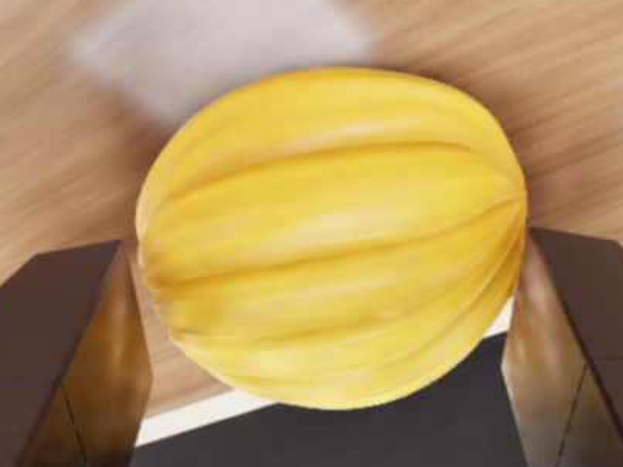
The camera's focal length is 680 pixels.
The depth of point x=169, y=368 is 14.2 cm.
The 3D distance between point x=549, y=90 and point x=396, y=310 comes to 3.1 cm.
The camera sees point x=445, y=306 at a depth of 7.8 cm.
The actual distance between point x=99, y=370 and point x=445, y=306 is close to 3.9 cm.
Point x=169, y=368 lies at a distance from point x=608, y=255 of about 9.5 cm.
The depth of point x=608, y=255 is 7.6 cm.
